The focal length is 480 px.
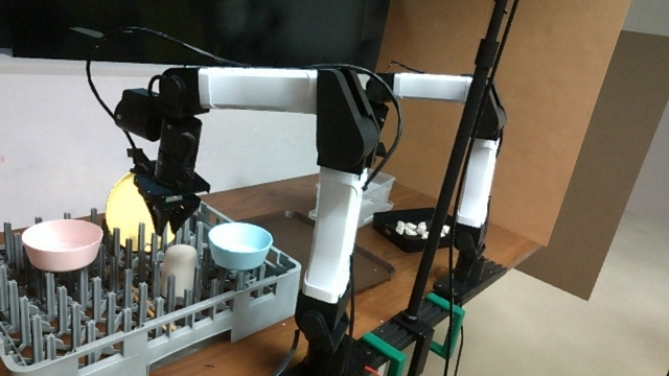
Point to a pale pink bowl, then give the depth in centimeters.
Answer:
(53, 252), 75.2 centimeters

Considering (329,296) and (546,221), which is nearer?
(329,296)

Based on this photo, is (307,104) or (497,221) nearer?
(307,104)

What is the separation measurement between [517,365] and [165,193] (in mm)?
1957

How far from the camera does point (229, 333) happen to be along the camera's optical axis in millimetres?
823

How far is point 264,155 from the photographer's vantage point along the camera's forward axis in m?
1.575

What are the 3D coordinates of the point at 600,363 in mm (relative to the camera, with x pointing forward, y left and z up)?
(2256, -1260, -834)

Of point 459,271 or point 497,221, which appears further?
point 497,221

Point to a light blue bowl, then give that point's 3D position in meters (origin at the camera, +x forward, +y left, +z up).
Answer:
(245, 245), at (0.961, 0.180, -0.117)

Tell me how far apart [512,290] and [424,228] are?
1667 mm

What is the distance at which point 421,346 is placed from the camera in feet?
2.955

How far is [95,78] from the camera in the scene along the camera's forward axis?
109.0 cm

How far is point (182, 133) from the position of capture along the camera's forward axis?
27.19 inches

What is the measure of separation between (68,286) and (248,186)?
2.446 feet

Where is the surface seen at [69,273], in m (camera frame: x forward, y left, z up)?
(0.854, 0.475, -0.153)

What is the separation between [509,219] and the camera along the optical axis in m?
1.571

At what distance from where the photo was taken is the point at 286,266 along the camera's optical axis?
945 mm

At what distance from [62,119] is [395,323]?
0.850 m

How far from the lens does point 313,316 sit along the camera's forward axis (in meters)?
0.672
